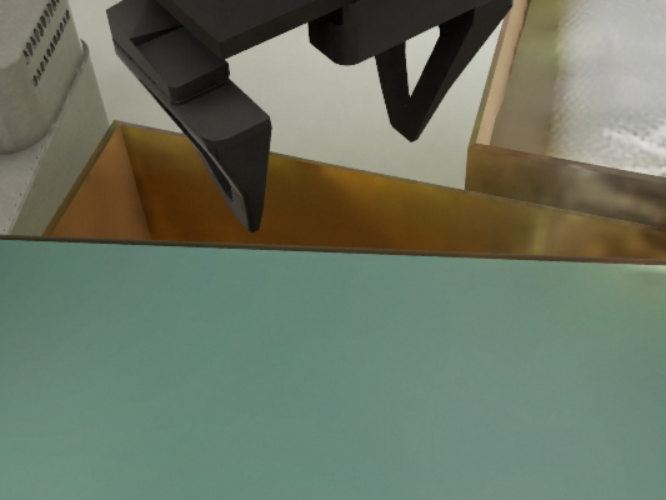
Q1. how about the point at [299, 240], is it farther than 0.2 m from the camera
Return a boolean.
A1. True

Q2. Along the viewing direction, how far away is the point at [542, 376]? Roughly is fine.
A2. 0.17 m.

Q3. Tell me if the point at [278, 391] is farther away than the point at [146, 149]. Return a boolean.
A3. False

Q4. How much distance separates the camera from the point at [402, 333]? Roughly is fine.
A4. 0.18 m.

